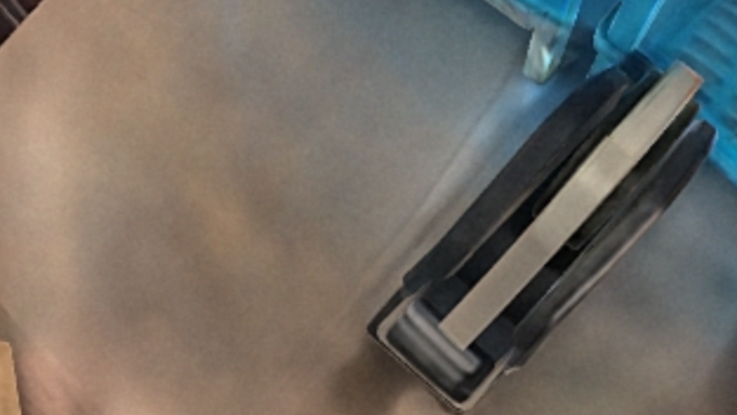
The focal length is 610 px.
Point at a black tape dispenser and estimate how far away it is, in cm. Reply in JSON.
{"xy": [493, 312], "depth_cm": 20.1}
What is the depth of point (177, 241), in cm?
29.1
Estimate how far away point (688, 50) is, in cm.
30.6
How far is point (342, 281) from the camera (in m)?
0.286
